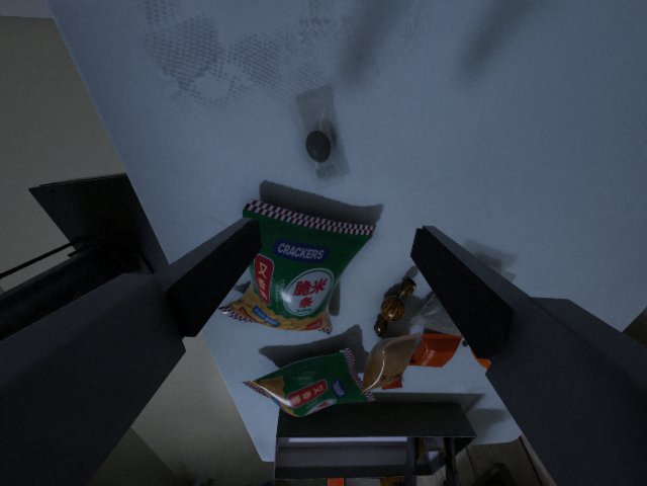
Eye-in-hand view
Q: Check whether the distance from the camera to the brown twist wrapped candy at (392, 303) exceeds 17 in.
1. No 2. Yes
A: 1.
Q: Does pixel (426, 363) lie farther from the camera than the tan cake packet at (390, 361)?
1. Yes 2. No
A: 1.
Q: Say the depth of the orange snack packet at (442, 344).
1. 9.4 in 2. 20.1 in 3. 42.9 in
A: 1.
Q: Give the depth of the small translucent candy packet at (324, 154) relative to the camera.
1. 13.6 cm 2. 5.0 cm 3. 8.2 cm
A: 1.
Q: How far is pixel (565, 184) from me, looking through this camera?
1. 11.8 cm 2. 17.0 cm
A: 2.
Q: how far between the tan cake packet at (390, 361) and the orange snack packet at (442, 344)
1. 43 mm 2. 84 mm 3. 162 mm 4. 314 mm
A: 2.
